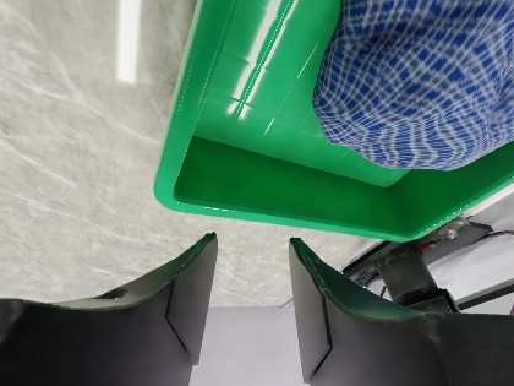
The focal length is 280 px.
Estimate how much forward motion is left before the fingertips draw even with the spot at (x=97, y=132). In millimeters, please. Answer in JSON. -> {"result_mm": 83}
With respect to the gripper, is the spot at (x=97, y=132) located on the left or on the right? Answer in JSON. -> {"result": "left"}
Want to know: the spot at (x=31, y=97) or the spot at (x=480, y=131), nearer the gripper tips? Answer in JSON. -> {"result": "spot at (x=480, y=131)"}
